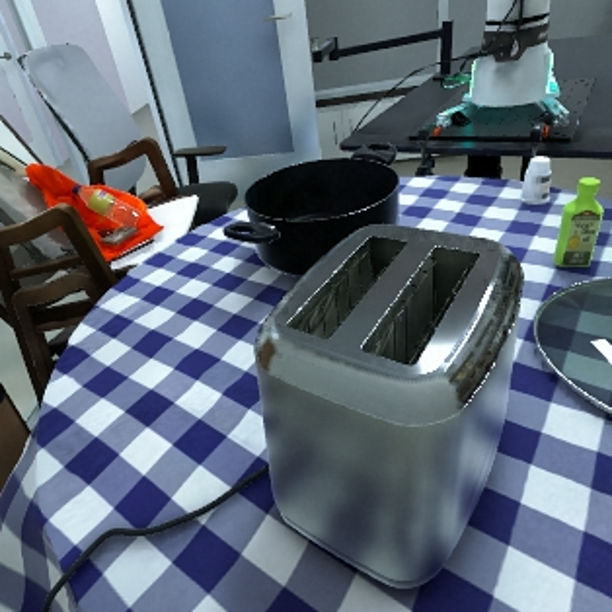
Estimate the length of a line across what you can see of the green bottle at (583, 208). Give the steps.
Real size ≈ 12.0 cm
Edge pixels: (569, 266), (591, 177)
Size in the image = sqrt((591 - 569)^2 + (266 - 177)^2) = 92 px
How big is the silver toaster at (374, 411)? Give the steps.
Real size ≈ 26.3 cm
Edge pixels: (353, 564), (401, 226)
Size in the image = sqrt((401 - 353)^2 + (564 - 226)^2) = 341 px
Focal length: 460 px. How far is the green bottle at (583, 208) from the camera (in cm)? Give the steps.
Distance = focal length * real size / size in the image = 460 * 12.0 / 92 = 60.0 cm
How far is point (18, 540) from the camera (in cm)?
46.2
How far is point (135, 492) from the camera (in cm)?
44.3
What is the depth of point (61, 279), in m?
1.10
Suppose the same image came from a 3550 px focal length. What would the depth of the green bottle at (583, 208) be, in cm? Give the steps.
Distance = focal length * real size / size in the image = 3550 * 12.0 / 92 = 463.0 cm
